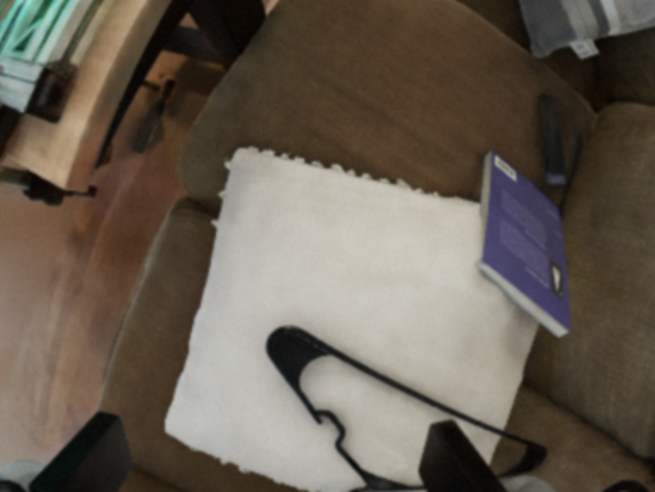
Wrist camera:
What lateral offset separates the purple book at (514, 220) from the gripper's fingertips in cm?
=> It's 27.2 cm right.
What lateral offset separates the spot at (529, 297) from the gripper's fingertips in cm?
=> It's 24.6 cm right.
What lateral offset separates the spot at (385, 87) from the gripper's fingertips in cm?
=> It's 13.7 cm right.
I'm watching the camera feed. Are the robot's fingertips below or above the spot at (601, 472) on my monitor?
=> The robot's fingertips appear above the spot at (601, 472) in the 2D image.
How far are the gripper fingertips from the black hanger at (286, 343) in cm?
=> My estimate: 20.8 cm.
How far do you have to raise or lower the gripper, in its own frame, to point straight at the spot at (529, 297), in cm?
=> It's 2.7 cm down in the gripper's frame.
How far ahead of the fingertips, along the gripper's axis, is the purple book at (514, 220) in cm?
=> Still 25.0 cm.
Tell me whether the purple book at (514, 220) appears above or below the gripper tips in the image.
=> The purple book at (514, 220) appears above the gripper tips in the image.
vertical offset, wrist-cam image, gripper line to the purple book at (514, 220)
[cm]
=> Offset is 4.8 cm up.
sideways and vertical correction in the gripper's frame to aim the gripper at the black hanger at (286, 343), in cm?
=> It's 0.1 cm left and 6.0 cm down.
